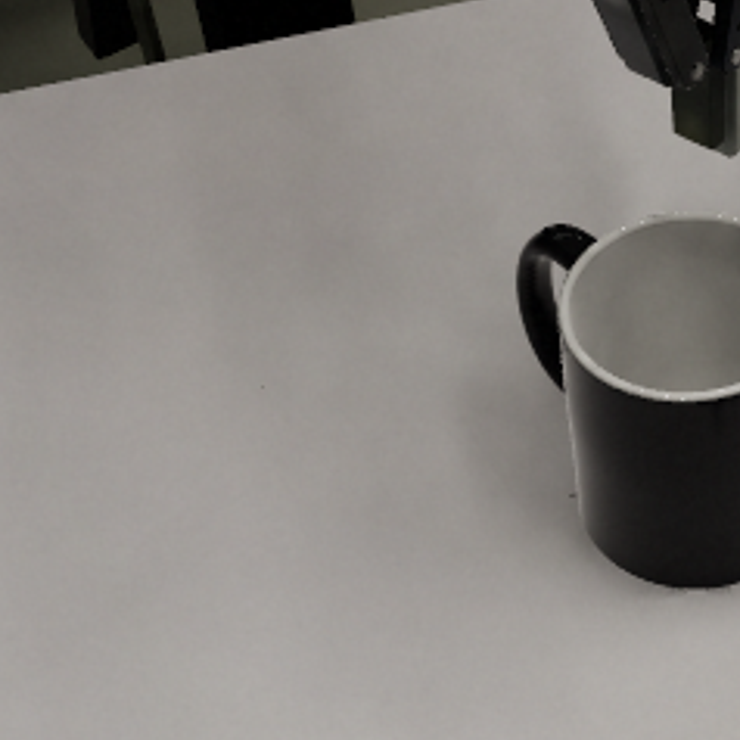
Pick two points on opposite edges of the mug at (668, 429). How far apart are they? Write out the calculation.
True size ≈ 12.4 cm
Edge pixels: (668, 212), (668, 586)
Apparent size = 586 − 212 = 374 px
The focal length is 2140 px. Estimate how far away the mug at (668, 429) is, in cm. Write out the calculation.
Distance from the camera = focal length × true size ÷ apparent size = 2140 × 12.4 ÷ 374 = 71.0 cm
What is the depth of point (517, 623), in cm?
71.0
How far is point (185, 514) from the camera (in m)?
0.75
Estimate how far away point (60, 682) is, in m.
0.71
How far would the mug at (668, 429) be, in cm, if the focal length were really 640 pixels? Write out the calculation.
Distance from the camera = focal length × true size ÷ apparent size = 640 × 12.4 ÷ 374 = 21.2 cm
